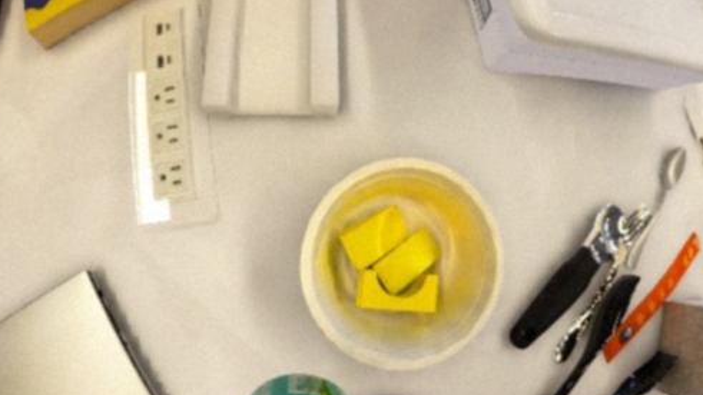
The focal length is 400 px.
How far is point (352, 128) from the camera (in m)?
0.338
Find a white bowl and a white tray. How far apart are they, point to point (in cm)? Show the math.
White bowl: at (427, 201), depth ≈ 31.5 cm
White tray: at (277, 25), depth ≈ 33.2 cm
Offset across the image ≈ 20.6 cm
Depth offset = 33.2 − 31.5 = 1.7 cm
Straight-line distance = √(offset across the image² + depth offset²) = √(20.6² + 1.7²) = 20.7 cm
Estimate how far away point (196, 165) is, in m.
0.337
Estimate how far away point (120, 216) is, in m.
0.337
